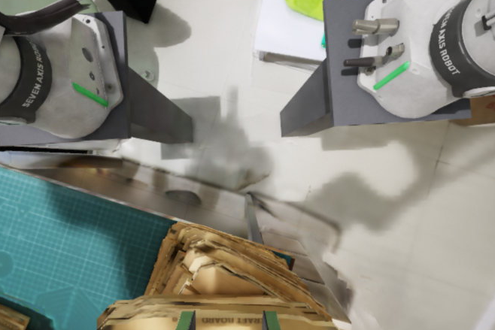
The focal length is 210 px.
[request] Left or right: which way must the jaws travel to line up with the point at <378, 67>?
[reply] The answer is right.
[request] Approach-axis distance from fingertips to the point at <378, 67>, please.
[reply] 0.20 m from the fingertips.
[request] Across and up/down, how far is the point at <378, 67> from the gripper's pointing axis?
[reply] The gripper should go 0.25 m right and 0.27 m up.
